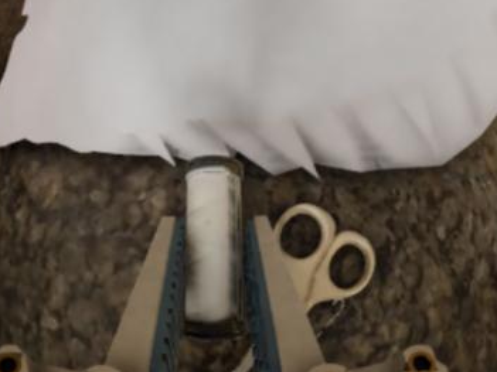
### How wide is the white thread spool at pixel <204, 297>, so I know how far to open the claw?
0.018 m

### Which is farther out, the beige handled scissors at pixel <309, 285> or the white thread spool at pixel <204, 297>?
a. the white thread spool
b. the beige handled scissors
b

